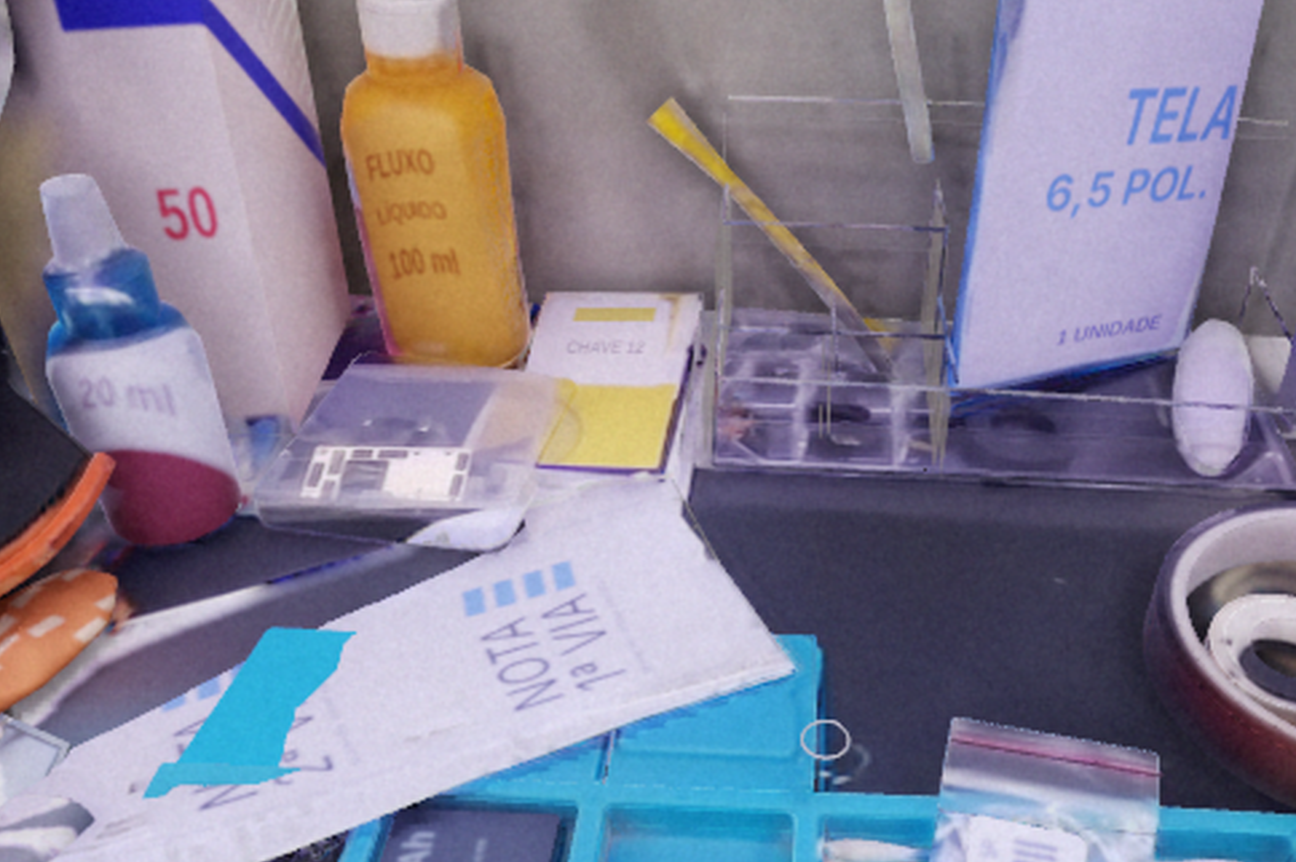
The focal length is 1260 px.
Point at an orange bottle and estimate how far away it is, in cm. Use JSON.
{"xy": [427, 290], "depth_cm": 34.5}
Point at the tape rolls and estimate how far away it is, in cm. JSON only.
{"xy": [1235, 737], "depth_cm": 26.3}
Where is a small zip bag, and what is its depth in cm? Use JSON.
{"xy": [1050, 836], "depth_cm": 23.9}
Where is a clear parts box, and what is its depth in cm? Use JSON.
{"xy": [376, 456], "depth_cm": 32.4}
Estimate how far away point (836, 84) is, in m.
0.36
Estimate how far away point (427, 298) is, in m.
0.35
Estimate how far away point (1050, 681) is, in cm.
28.8
